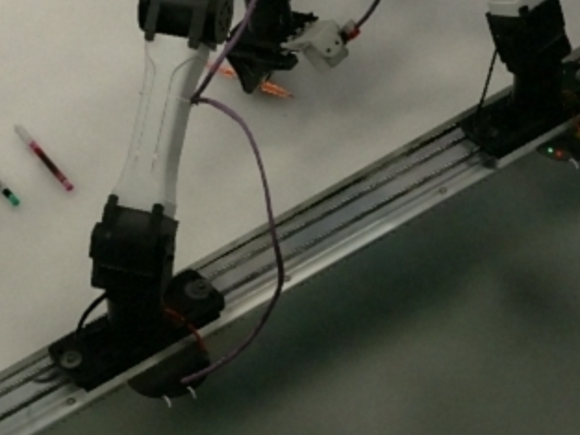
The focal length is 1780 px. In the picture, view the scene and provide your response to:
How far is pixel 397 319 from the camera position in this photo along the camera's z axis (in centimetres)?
202.1

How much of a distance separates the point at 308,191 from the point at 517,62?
30.1 cm

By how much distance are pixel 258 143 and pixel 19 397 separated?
1.613ft

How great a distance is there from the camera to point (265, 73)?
7.397 feet

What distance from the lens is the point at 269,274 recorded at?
208.4 cm

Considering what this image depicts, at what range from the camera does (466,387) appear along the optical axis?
1.943 m

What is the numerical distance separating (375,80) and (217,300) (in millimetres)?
470

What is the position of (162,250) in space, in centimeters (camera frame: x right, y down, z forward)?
(-13.7, 3.6, 191.1)

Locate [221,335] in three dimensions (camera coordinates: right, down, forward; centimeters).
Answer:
(-7.7, 13.4, 201.1)

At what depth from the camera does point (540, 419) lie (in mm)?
1907

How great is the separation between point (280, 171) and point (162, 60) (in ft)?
1.100

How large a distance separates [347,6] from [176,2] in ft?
1.889

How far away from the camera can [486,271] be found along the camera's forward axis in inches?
81.63

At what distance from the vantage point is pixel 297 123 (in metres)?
2.284

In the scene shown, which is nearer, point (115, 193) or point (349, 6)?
point (115, 193)

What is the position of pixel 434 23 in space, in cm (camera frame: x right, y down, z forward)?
(19.8, -26.6, 243.1)

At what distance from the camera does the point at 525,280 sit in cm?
206.0

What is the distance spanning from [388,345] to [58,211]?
18.03 inches

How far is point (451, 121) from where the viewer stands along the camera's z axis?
228.6 centimetres
